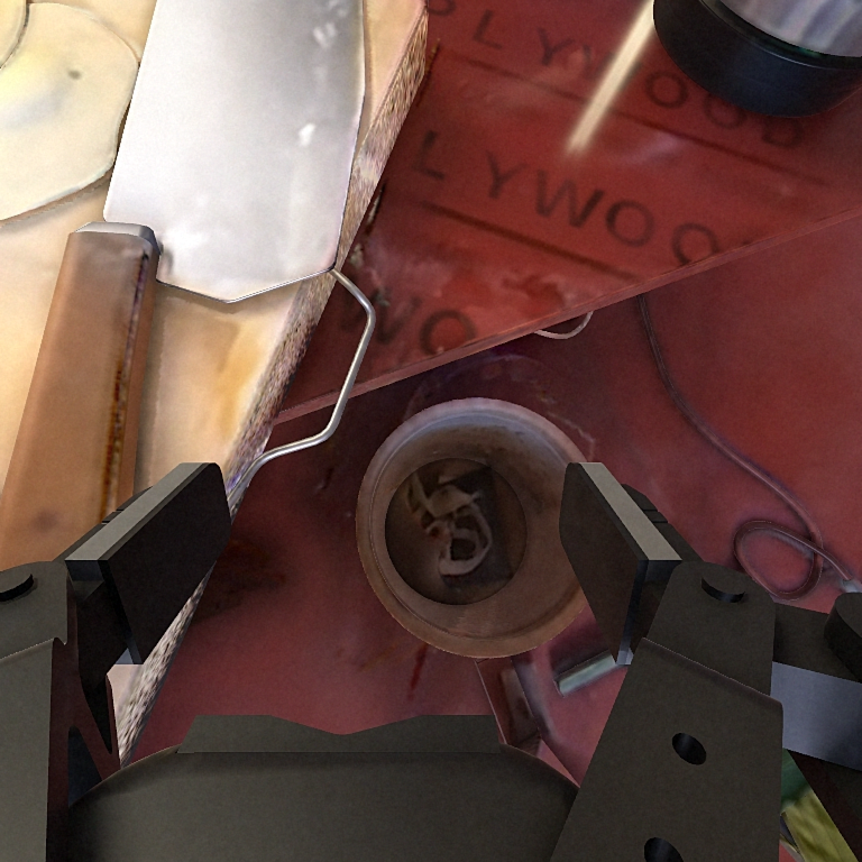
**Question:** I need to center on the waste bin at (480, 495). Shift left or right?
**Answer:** right

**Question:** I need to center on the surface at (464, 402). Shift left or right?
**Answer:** right

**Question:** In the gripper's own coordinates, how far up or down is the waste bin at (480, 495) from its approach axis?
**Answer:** down 21.4 cm

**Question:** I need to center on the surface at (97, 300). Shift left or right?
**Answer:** left

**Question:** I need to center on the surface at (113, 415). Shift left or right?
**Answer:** left

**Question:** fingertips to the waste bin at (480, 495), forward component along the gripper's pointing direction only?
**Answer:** around 36.1 cm

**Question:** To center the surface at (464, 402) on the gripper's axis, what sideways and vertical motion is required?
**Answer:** right 3.8 cm; down 6.9 cm

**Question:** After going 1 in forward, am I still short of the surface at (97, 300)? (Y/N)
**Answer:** Y

